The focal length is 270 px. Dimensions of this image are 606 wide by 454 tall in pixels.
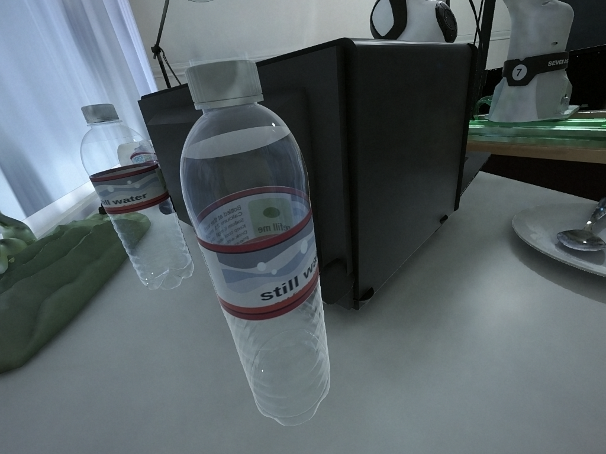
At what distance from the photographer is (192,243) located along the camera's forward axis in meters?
0.398

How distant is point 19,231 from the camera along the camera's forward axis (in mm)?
343

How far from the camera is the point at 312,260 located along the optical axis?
0.417ft

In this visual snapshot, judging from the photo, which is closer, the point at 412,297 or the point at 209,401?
the point at 209,401

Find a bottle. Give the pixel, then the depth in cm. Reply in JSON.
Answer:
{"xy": [130, 181], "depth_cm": 24.3}

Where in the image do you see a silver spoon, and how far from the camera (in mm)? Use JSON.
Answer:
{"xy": [589, 239], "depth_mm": 282}

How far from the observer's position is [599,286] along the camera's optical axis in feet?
0.767

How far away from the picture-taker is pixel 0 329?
0.233 m

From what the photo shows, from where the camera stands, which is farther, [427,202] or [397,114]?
[427,202]

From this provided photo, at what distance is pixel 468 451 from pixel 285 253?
150mm

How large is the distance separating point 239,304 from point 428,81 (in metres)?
0.208

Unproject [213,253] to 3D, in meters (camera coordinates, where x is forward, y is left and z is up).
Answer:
(0.107, 0.036, -0.011)

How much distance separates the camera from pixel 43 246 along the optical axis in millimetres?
336

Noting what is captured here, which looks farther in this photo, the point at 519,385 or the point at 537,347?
the point at 537,347

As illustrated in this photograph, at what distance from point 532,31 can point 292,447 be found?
88.7cm

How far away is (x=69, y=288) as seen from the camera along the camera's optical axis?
285 mm

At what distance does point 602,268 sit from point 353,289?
0.231m

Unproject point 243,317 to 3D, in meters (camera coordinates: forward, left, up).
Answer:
(0.121, 0.027, -0.041)

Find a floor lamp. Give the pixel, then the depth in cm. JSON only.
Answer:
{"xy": [155, 49], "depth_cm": 131.4}

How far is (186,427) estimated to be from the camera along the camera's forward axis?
17.1 cm
